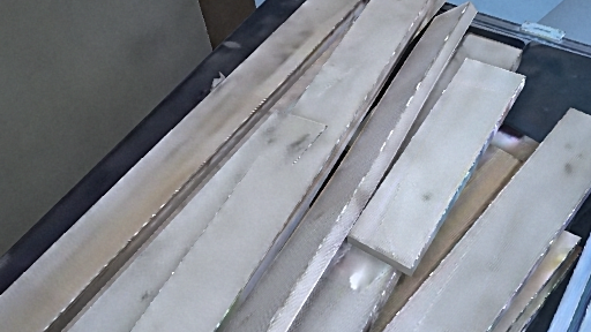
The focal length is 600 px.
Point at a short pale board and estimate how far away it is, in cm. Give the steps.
Location: (463, 135)
Edges: (408, 143), (469, 178)
Span in pixels = √((469 − 408)² + (178 − 143)²) = 70 px
Actual span ≈ 6.4 cm
Depth = focal length × actual span / span in pixels = 600 × 6.4 / 70 = 54.9 cm
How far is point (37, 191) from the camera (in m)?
0.813
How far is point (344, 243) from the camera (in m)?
0.496
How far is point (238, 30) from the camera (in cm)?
74.6
